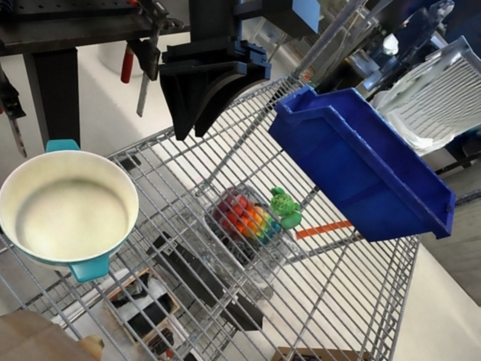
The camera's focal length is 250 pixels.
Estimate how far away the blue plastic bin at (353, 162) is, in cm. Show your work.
Actual size ≈ 35.6 cm
Opposite edges: (292, 93), (426, 232)
Size in the image = √((426 - 292)² + (232 - 93)²) = 193 px
Depth = focal length · actual size / size in the image = 250 · 35.6 / 193 = 46.1 cm
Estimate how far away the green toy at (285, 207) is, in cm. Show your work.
Actual size ≈ 7.8 cm
Opposite edges: (273, 187), (296, 225)
Size in the image = √((296 - 273)² + (225 - 187)²) = 44 px
Depth = focal length · actual size / size in the image = 250 · 7.8 / 44 = 44.3 cm
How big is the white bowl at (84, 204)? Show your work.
Actual size ≈ 12.7 cm
Opposite edges: (9, 175), (125, 241)
Size in the image = √((125 - 9)² + (241 - 175)²) = 133 px
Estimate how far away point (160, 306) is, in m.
0.303
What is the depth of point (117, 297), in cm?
61.8
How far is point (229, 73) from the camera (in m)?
0.237
